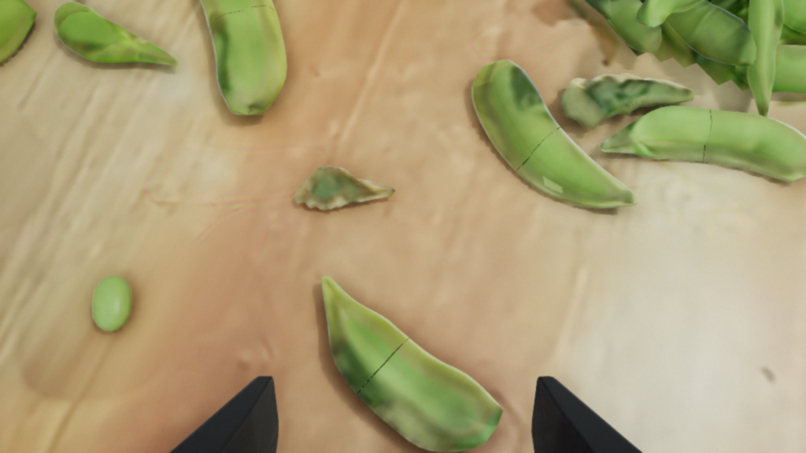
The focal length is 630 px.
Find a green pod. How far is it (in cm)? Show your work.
Location: (401, 394)
Endpoints: (384, 364), (483, 445)
Size in the image = √((483 − 384)² + (445 − 364)²) = 128 px
Physical size ≈ 2.9 cm
Distance from the camera = focal length × physical size / size in the image = 630 × 2.9 / 128 = 14.3 cm
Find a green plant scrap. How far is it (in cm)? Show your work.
Location: (578, 97)
Endpoints: (562, 107), (687, 88)
Size in the image = √((687 − 562)² + (107 − 88)²) = 126 px
Physical size ≈ 3.8 cm
Distance from the camera = focal length × physical size / size in the image = 630 × 3.8 / 126 = 19.0 cm
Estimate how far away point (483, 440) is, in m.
0.141
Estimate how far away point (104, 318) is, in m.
0.151
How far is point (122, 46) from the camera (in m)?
0.182
